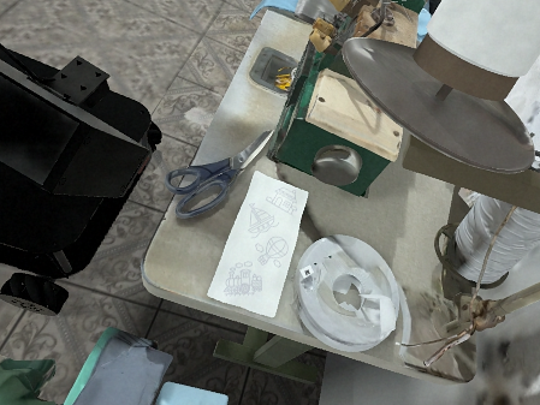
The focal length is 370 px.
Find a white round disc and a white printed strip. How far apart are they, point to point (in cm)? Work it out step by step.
White round disc: pixel (345, 252), depth ≈ 55.7 cm
White printed strip: pixel (251, 239), depth ≈ 53.0 cm
Gap across the image ≈ 13.8 cm
Depth gap = 55.7 - 53.0 = 2.7 cm
Straight-line distance = sqrt(gap across the image^2 + depth gap^2) = sqrt(13.8^2 + 2.7^2) = 14.1 cm
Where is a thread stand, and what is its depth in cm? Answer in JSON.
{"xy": [497, 137], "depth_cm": 24.6}
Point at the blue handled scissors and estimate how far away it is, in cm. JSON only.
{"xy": [242, 159], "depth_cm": 57.9}
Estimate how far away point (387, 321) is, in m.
0.509
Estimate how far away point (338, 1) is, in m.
0.546
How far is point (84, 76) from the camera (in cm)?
28.0
